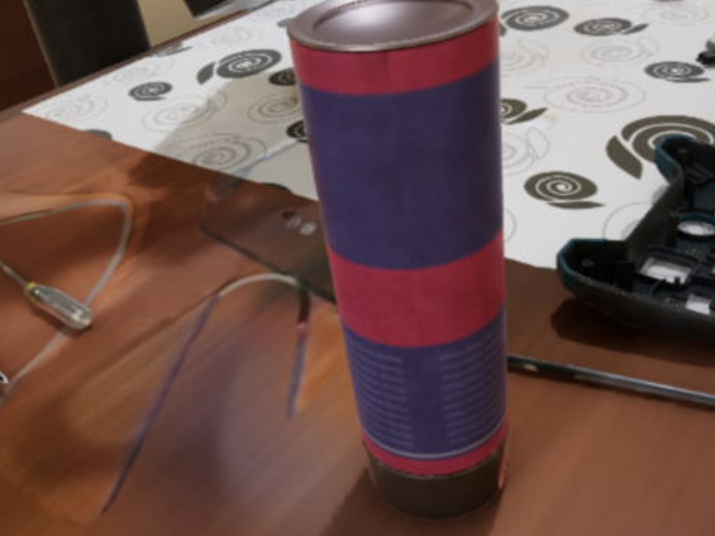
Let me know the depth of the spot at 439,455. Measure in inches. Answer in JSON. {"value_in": 9.7}
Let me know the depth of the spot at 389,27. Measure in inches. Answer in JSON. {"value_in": 7.8}
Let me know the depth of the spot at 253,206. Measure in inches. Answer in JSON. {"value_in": 18.8}
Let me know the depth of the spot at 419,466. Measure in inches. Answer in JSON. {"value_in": 9.8}
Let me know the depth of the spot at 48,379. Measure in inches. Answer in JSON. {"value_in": 14.3}
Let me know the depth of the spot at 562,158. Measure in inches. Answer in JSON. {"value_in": 18.7}
